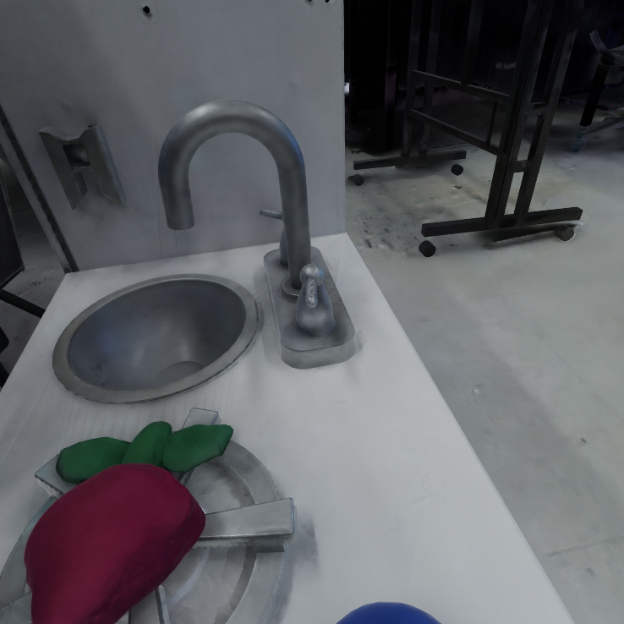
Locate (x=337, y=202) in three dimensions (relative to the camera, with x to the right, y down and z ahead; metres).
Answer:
(0.027, -0.117, 0.444)

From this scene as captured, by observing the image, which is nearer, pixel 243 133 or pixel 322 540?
pixel 322 540

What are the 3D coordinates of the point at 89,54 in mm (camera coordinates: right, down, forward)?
(-177, -204, 330)

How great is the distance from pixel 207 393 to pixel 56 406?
4.10 inches

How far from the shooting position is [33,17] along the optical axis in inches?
12.23

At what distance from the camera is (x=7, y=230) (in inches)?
7.13

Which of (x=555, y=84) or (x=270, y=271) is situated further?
(x=555, y=84)

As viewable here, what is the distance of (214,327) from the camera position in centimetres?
40.7

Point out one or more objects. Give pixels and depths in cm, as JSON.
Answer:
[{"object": "gray sink bowl", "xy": [101, 349], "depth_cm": 36.9}, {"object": "faucet handle", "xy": [318, 309], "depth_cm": 28.9}, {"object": "magenta toy", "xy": [82, 569], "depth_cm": 13.2}, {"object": "faucet spout", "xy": [181, 215], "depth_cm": 28.1}]

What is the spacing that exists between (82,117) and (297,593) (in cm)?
38.7

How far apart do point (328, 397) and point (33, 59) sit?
1.136ft

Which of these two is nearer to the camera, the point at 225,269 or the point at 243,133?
the point at 243,133

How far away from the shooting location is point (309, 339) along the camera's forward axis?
29.9cm

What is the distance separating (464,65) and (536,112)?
1.029 feet

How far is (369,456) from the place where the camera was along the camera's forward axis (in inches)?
9.33

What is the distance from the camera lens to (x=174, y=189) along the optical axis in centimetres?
27.1

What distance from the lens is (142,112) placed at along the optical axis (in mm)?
360

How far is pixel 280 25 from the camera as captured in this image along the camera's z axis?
343mm
